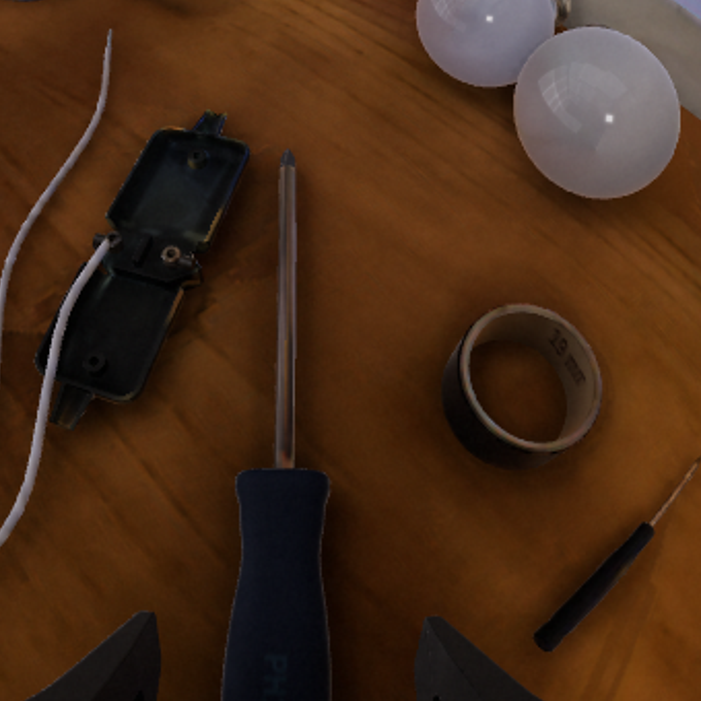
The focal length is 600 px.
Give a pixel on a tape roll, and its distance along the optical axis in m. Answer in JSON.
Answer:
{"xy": [557, 345], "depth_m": 0.168}

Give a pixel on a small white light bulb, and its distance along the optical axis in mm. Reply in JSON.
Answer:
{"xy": [479, 7], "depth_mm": 181}

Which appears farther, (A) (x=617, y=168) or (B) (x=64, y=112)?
(B) (x=64, y=112)

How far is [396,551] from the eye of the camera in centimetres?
14.8

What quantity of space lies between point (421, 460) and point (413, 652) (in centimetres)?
5.1

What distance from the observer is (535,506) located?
15.7 cm

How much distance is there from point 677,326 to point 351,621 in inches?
5.65

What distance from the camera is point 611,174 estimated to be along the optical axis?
0.171 meters

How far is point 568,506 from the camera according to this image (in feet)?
0.518

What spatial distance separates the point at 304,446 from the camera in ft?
0.514

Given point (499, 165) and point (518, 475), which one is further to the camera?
point (499, 165)

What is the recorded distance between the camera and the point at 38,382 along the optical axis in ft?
0.507

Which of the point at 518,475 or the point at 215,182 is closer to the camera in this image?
the point at 518,475

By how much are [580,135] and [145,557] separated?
171mm

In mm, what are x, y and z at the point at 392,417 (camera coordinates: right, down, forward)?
(12, 18, 163)

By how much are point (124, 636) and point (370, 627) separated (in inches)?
2.92

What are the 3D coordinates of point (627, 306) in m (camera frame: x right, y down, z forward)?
(0.094, -0.015, 0.188)

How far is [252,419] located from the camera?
0.518 ft

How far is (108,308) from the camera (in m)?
0.163
